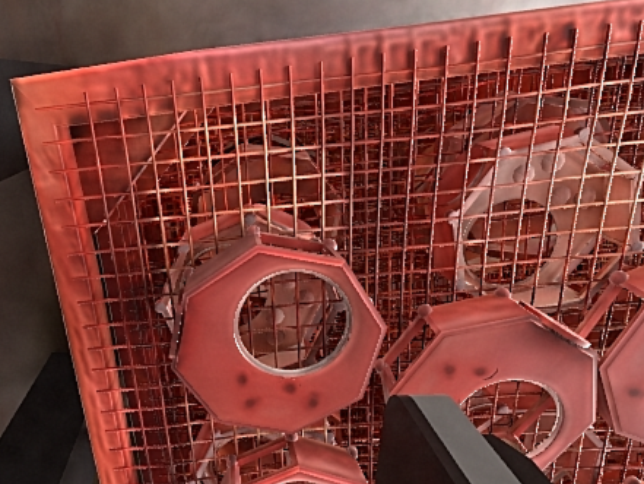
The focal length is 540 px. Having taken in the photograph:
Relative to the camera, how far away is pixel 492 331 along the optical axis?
32.5 centimetres

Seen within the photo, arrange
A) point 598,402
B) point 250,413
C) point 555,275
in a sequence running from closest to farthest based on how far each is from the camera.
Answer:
point 250,413 → point 598,402 → point 555,275

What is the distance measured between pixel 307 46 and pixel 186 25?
0.81 m

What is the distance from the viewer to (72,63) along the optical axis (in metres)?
0.98

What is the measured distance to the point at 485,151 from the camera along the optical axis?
0.38 meters

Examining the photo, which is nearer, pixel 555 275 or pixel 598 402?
pixel 598 402

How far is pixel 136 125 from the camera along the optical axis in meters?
0.32

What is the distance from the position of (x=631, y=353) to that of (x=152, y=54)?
0.93m

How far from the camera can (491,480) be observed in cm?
5.7

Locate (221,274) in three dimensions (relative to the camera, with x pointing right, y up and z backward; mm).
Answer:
(-56, -17, -286)

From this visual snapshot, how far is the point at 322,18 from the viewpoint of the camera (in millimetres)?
1054

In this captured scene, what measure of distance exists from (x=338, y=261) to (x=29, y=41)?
94.6cm

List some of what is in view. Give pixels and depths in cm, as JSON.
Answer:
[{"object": "red mesh tray", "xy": [108, 148], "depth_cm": 31.5}]

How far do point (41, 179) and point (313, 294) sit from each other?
7.94 inches

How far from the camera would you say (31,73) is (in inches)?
28.92

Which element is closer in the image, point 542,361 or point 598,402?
point 542,361

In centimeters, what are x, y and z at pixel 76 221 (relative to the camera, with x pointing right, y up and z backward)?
(-14.8, 1.3, -30.1)

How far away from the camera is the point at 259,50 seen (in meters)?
0.29
